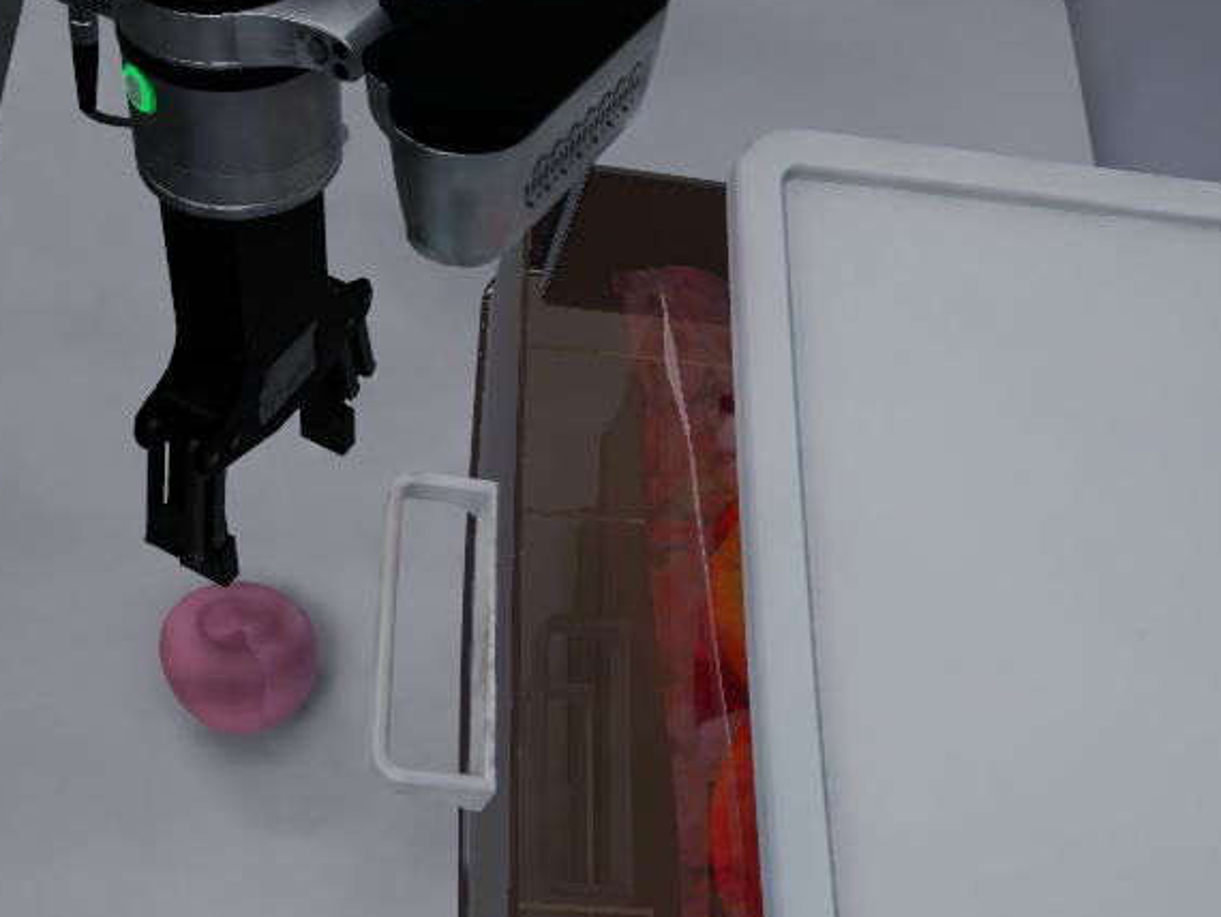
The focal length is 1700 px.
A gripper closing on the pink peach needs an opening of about 6.3cm.
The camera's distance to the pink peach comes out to 70.4cm.
